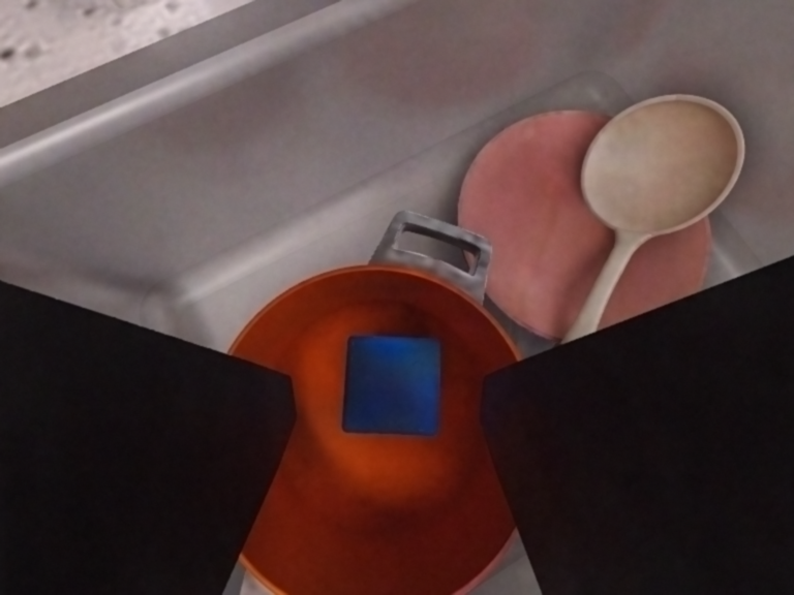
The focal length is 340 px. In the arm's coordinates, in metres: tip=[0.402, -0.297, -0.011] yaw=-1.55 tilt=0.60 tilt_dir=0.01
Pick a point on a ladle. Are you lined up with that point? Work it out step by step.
Ladle: at (663, 164)
Spot straight below the gripper: (389, 386)
Gap right in the image ≈ 0.105 m
Gap up in the image ≈ 0.081 m
Image right, in the arm's axes = (cos(yaw), sin(yaw)) = (cos(-1.55), sin(-1.55)) = (0.021, -1.000)
Image up, in the arm's axes = (-sin(yaw), cos(yaw)) = (1.000, 0.021)
Move = gap right × image right + gap up × image up = 0.105 × (0.021, -1.000) + 0.081 × (1.000, 0.021) = (0.083, -0.103) m
Goal = tip + move = (0.402, -0.297) + (0.083, -0.103) = (0.485, -0.400) m
Distance to move = √(0.083² + (-0.103)²) = 0.132 m
Lined up (within 0.02 m)? 0.132 ≥ 0.02, so no
